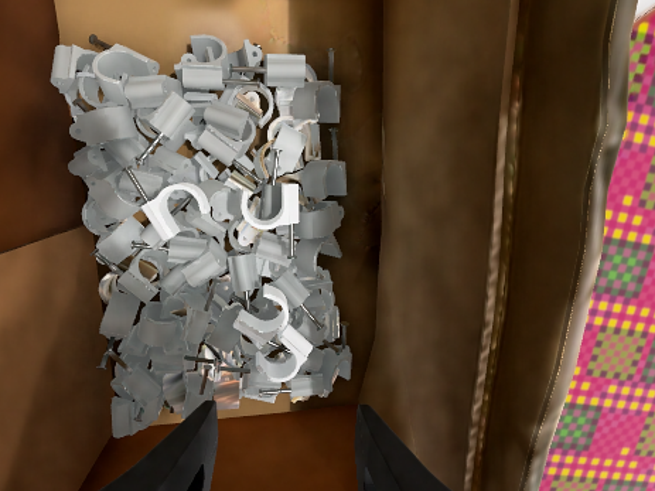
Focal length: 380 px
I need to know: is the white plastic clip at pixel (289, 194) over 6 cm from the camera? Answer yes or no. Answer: Yes
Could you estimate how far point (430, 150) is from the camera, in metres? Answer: 0.121 m
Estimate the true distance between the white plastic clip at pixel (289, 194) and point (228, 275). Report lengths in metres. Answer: 0.060 m
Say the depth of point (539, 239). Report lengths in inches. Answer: 3.3 in
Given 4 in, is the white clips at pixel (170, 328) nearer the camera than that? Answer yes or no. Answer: No
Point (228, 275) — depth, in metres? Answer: 0.183 m
